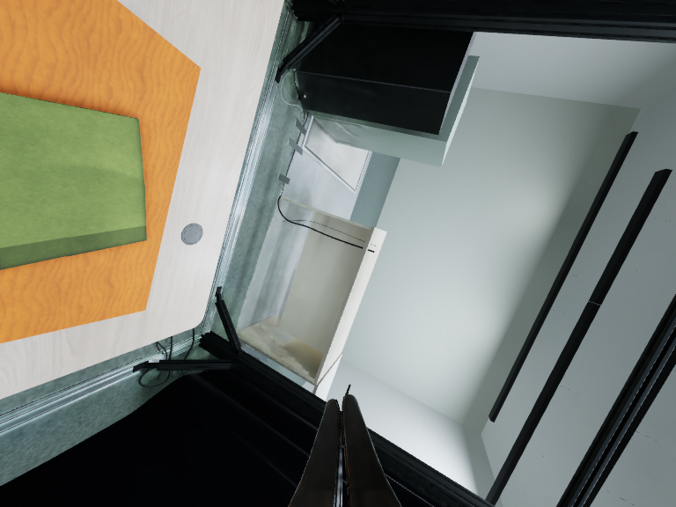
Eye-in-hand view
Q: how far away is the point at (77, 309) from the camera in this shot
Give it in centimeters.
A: The depth of the point at (77, 309) is 29.0cm.
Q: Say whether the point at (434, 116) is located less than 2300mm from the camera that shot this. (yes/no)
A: Yes
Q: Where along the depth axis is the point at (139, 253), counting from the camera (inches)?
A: Relative to the camera, the point at (139, 253) sits at a depth of 13.1in.
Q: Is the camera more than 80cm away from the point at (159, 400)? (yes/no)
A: Yes
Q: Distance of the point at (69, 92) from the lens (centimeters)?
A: The depth of the point at (69, 92) is 22.5cm.
